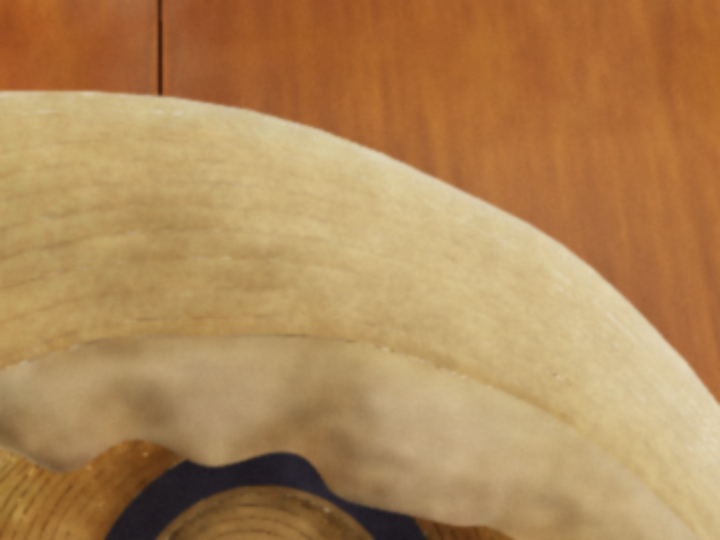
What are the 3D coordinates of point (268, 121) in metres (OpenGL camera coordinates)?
(-0.022, 0.034, -0.122)

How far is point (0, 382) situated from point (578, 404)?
0.356ft

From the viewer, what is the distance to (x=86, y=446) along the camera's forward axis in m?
0.097

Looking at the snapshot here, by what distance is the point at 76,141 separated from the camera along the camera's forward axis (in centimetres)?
9.9

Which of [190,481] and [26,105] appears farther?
[190,481]

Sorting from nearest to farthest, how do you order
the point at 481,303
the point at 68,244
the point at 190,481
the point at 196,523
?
the point at 68,244 → the point at 481,303 → the point at 190,481 → the point at 196,523

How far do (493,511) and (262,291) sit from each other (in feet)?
0.199

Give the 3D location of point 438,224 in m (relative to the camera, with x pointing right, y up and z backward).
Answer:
(0.016, 0.010, -0.121)

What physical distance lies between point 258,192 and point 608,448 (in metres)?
0.082

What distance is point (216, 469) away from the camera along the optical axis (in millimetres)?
152

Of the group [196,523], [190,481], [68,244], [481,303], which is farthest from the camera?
[196,523]

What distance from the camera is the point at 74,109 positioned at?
4.09 inches

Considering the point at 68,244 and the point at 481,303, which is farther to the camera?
the point at 481,303

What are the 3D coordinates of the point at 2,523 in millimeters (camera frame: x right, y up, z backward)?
(-116, -82, -152)

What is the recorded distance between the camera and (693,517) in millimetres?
107

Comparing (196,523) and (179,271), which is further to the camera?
(196,523)

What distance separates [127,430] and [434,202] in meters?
0.083

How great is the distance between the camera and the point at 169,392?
0.305 ft

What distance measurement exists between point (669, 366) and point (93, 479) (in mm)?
172

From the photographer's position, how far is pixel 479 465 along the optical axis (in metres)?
0.097

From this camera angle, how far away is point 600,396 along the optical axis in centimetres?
11.3

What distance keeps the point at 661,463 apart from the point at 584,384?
19mm

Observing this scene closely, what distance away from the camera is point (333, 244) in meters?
0.106
